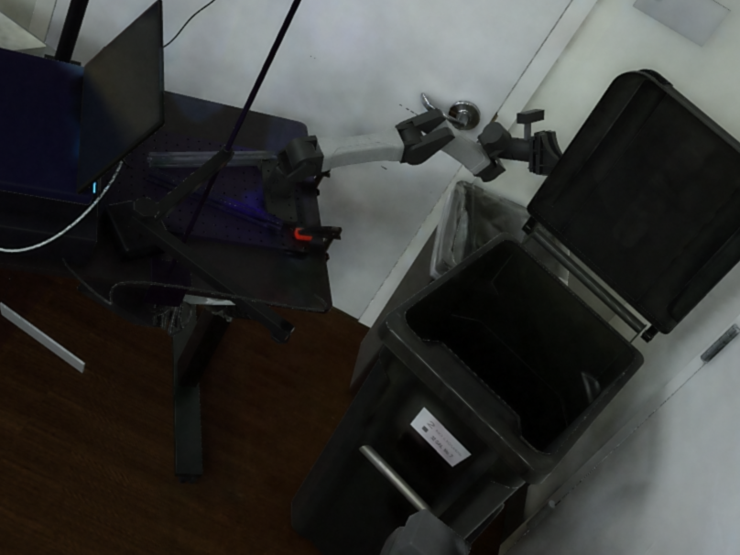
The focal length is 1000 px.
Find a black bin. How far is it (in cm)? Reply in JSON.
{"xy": [481, 337], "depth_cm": 265.5}
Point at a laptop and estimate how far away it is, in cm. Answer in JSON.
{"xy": [88, 127], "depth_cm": 193.4}
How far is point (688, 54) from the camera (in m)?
2.525
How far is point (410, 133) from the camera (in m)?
2.331
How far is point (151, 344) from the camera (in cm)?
285.0
